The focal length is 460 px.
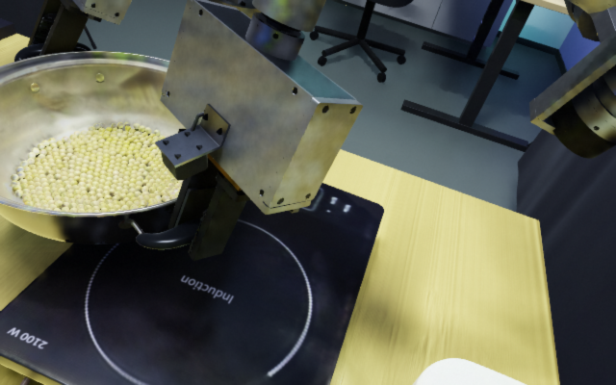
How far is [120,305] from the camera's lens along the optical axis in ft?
1.359

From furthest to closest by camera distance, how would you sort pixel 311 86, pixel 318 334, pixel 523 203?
pixel 523 203
pixel 318 334
pixel 311 86

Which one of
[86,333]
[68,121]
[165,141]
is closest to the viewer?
[165,141]

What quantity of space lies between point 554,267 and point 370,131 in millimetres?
1199

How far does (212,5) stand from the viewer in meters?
0.324

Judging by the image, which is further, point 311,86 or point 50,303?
point 50,303

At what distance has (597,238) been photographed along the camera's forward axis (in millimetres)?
1102

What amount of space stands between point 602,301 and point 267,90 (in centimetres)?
103.3

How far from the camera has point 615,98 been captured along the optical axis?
35.4 centimetres

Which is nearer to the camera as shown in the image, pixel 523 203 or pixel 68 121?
pixel 68 121

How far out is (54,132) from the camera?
1.740 ft

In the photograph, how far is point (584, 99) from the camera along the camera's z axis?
37.3 cm

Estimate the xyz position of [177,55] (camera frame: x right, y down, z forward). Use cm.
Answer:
(-9.6, -10.1, 33.4)

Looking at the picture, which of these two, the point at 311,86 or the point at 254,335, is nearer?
the point at 311,86

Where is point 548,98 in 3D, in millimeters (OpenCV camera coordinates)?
(207, -81, 392)

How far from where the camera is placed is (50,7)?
52.5cm

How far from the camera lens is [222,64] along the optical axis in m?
0.302

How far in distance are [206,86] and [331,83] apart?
0.291 feet

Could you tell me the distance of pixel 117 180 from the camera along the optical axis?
0.495m

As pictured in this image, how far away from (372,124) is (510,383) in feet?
6.815

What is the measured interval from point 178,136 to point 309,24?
0.377ft

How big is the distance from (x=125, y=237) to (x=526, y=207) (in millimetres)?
1540

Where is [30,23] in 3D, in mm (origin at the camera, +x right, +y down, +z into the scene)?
(-1067, -649, 1750)
